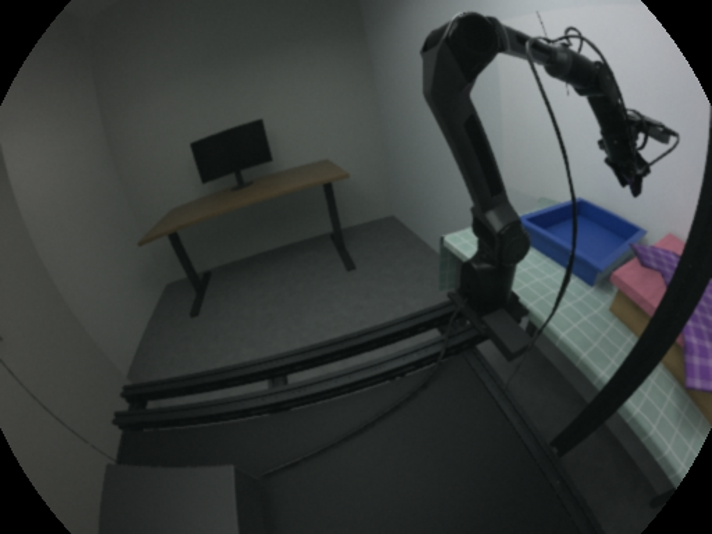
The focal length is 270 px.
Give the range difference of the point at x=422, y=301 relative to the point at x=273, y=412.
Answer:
1230 millimeters.
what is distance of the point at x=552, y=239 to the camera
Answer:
511 millimeters.
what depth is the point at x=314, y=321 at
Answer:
1611 millimeters.
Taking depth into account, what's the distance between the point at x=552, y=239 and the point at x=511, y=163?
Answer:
679 millimeters.
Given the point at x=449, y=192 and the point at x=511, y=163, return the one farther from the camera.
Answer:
The point at x=449, y=192.
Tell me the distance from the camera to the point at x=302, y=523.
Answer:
222 millimeters.
